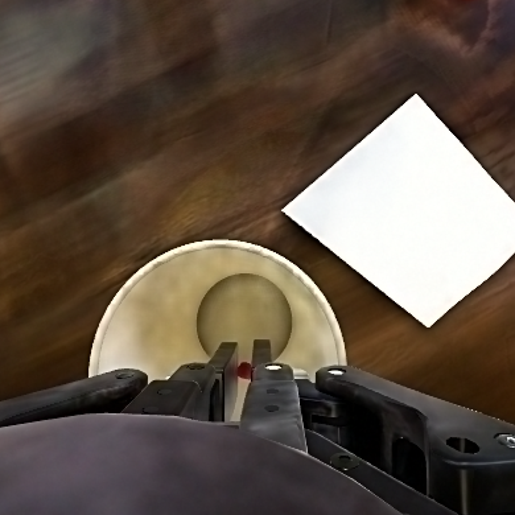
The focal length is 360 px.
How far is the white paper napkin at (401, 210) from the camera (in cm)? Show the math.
Real size ≈ 12.2 cm
Opposite edges: (348, 151), (472, 289)
Size in the image = √((472 - 348)² + (289 - 151)²) = 186 px
Depth = focal length × real size / size in the image = 360 × 12.2 / 186 = 23.6 cm
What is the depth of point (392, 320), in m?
0.239
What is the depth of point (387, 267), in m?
0.240
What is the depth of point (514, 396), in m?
0.234
